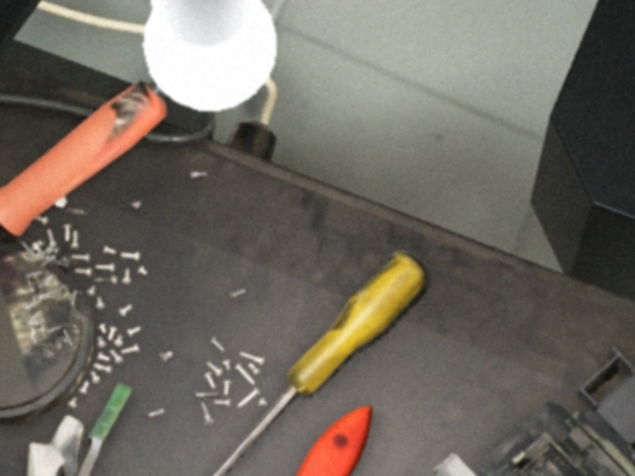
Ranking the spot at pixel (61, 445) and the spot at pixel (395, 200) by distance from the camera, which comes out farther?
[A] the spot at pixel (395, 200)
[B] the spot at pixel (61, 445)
A
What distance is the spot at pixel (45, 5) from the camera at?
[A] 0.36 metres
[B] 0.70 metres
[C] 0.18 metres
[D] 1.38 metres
D
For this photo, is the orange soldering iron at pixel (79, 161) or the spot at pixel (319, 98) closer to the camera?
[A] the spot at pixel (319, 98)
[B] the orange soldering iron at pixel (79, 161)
B
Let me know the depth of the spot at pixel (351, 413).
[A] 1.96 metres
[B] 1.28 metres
B
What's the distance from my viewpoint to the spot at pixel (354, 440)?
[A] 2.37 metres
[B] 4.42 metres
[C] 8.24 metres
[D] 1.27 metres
D
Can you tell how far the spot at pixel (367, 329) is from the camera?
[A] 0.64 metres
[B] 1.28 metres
B
